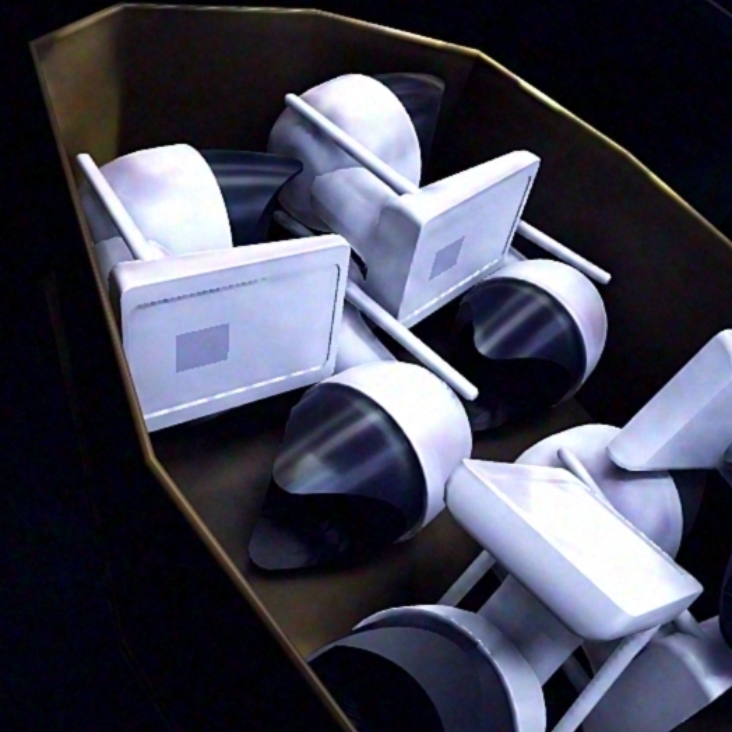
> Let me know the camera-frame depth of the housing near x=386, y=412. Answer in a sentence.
Its depth is about 502 mm.
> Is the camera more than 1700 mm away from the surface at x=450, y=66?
nope
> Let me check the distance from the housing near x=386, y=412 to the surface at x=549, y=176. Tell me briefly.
approx 307 mm
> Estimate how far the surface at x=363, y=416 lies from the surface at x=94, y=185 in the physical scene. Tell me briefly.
roughly 216 mm
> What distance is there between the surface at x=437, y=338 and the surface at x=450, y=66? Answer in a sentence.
It comes to 227 mm.
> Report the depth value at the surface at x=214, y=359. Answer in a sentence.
The surface at x=214, y=359 sits about 492 mm away.
